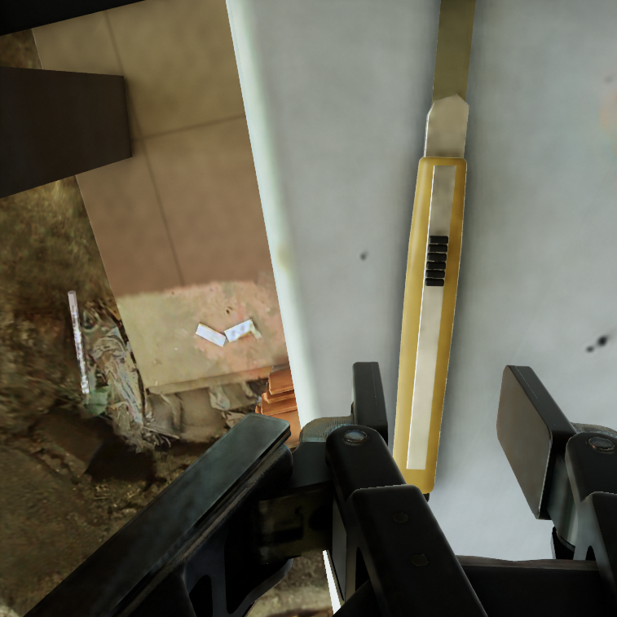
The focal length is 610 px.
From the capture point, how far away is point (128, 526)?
0.091 m

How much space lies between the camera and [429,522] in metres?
0.091

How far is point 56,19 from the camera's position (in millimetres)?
828

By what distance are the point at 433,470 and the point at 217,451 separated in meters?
0.117

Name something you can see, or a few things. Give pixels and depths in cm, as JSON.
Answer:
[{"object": "white paper scraps", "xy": [233, 332], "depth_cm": 97.2}, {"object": "yellow utility knife", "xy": [423, 274], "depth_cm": 18.3}]

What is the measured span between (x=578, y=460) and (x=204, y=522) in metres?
0.069

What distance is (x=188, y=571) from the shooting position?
0.091m

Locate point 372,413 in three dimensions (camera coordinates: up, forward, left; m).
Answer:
(-0.023, 0.134, -0.014)

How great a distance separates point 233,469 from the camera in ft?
0.341

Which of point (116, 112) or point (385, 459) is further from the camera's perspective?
point (116, 112)

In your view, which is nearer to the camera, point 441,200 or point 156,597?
point 156,597

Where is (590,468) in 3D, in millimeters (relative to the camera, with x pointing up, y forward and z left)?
(-29, 111, -51)

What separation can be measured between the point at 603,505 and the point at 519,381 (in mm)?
57

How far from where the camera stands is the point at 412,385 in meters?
0.195

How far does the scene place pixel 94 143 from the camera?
2.459 feet

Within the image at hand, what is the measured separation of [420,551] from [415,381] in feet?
0.366

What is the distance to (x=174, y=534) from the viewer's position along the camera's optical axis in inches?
3.51

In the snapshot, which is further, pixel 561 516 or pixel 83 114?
pixel 83 114
